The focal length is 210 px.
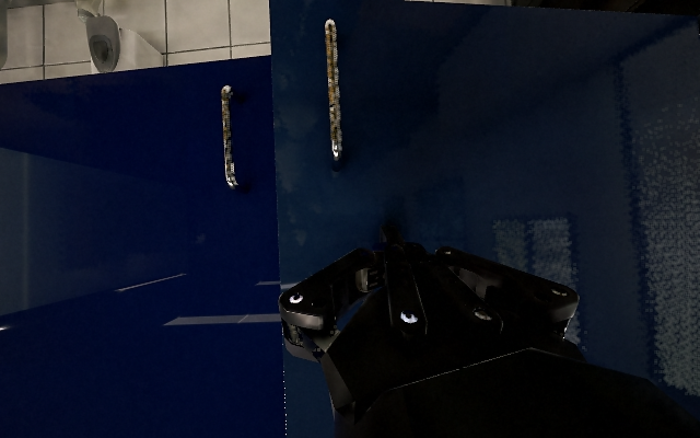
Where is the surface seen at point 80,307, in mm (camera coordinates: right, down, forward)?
(-303, 99, 236)

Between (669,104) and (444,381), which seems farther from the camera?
(669,104)

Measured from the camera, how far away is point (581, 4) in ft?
1.346

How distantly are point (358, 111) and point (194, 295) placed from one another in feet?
0.836

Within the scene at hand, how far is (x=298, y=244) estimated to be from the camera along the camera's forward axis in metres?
0.169

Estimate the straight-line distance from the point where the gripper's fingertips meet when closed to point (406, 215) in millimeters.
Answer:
25

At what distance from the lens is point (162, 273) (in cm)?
23.3

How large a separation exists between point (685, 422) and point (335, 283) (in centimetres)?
8.8

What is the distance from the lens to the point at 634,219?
0.199 m

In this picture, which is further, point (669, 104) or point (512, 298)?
point (669, 104)

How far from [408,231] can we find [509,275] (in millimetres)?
85

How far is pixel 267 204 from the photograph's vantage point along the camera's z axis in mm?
230

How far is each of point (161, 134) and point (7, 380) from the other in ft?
1.074

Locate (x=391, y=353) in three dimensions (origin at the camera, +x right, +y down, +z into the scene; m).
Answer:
(0.013, 0.042, 0.065)

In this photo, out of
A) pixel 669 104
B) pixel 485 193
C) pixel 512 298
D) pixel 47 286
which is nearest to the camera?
pixel 512 298

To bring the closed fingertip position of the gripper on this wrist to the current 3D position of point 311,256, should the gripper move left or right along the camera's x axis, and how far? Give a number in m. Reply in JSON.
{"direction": "left", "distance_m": 0.062}

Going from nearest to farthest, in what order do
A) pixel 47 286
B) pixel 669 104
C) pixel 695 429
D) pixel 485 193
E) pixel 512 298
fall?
pixel 695 429 → pixel 512 298 → pixel 485 193 → pixel 669 104 → pixel 47 286

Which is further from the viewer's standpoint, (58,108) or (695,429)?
(58,108)

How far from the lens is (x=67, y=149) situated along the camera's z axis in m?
0.244

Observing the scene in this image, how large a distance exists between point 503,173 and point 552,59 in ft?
0.404

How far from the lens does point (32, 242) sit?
24.2 cm

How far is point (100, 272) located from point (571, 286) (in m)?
0.484

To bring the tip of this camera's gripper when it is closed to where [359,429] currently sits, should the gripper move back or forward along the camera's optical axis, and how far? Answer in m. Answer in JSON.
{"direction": "back", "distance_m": 0.131}

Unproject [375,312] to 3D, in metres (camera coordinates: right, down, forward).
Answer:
(0.010, 0.036, 0.082)

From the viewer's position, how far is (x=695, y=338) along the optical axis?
199mm

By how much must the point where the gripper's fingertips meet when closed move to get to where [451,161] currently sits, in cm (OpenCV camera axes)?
(5.8, -6.5, 1.2)

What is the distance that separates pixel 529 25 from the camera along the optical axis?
0.198 metres
